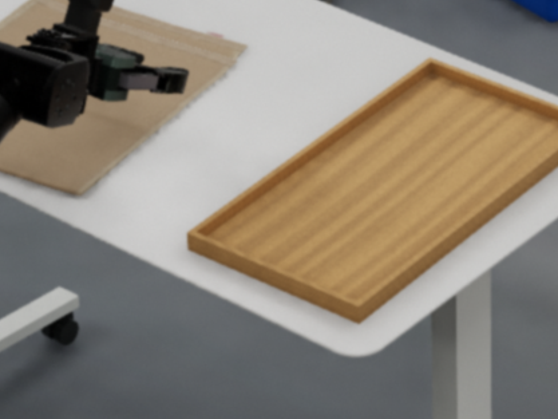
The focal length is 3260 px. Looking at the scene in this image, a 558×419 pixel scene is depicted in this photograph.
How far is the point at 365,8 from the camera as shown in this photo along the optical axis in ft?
19.622

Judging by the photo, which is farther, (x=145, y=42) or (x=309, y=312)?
(x=145, y=42)

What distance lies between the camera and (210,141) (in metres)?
4.126

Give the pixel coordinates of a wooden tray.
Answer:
[296, 283]

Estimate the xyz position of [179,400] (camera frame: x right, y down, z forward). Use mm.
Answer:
(-151, 292, 4989)

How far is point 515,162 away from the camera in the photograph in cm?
404.4

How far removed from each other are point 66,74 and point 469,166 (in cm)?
58.4

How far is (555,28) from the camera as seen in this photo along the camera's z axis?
5.896m

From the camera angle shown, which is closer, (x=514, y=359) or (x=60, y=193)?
(x=60, y=193)

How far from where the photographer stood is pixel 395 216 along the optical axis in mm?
3957

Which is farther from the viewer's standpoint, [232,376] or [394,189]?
[232,376]

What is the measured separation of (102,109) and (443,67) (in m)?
0.443

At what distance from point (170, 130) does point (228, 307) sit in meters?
1.077

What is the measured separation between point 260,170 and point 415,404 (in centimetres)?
98.6

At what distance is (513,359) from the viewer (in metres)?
5.049

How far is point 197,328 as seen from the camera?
5.148 meters

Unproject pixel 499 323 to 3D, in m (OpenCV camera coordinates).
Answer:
(0.348, 0.179, 5.131)

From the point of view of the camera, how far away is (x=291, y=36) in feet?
14.202
